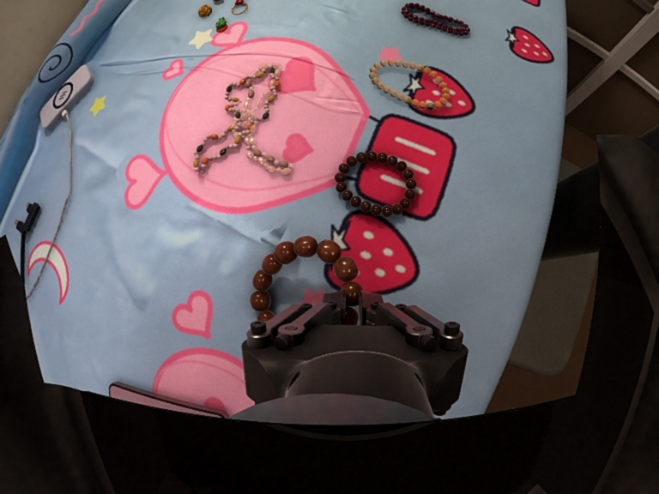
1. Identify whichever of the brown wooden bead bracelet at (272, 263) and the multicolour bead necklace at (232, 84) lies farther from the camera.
multicolour bead necklace
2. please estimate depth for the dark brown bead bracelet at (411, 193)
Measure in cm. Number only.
27.4
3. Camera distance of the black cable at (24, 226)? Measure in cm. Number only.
30.1
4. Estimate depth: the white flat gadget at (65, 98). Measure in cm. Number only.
32.1
